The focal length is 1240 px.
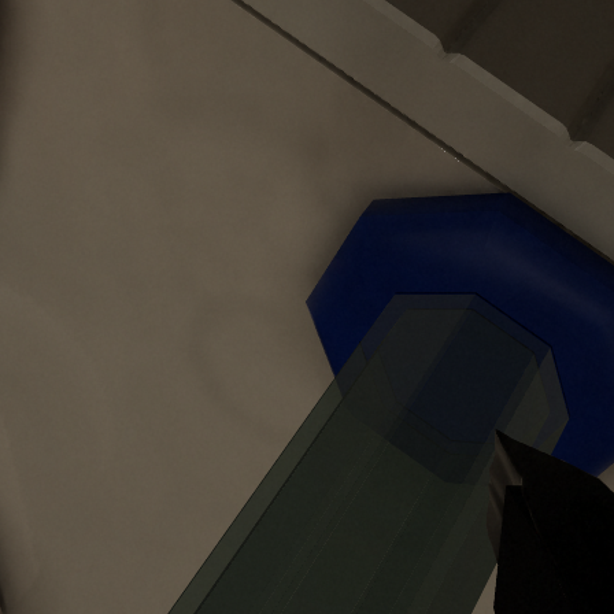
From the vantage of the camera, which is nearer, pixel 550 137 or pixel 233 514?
pixel 550 137

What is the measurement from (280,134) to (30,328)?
103 millimetres

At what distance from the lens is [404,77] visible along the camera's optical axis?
209 mm

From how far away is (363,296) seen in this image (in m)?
0.23

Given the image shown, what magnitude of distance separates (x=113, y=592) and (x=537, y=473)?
269mm

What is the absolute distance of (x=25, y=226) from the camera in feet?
0.91

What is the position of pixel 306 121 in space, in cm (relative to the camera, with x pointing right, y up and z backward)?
(0.0, 3.3, -22.4)

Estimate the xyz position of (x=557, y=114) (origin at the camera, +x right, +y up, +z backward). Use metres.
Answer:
(0.040, 0.031, -0.202)

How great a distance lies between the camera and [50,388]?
1.028ft

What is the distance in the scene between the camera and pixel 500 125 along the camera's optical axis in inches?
8.09

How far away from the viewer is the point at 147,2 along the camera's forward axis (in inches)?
8.83

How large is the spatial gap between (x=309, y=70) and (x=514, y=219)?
4.4 cm

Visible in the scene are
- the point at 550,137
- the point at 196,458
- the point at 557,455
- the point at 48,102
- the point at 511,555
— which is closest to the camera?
the point at 511,555

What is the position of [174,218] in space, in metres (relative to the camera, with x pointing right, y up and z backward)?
(-0.027, 0.018, -0.254)

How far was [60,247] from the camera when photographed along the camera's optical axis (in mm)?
277

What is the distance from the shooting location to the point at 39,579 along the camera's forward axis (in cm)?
38.0

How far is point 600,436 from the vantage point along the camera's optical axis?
0.22 metres

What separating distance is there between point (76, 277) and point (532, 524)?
0.19 m

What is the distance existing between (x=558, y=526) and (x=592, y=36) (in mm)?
135

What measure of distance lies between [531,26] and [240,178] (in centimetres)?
6.1

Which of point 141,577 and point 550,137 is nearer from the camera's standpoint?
point 550,137

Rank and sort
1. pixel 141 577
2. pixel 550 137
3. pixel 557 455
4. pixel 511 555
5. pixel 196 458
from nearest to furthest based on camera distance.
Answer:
pixel 511 555 → pixel 550 137 → pixel 557 455 → pixel 196 458 → pixel 141 577
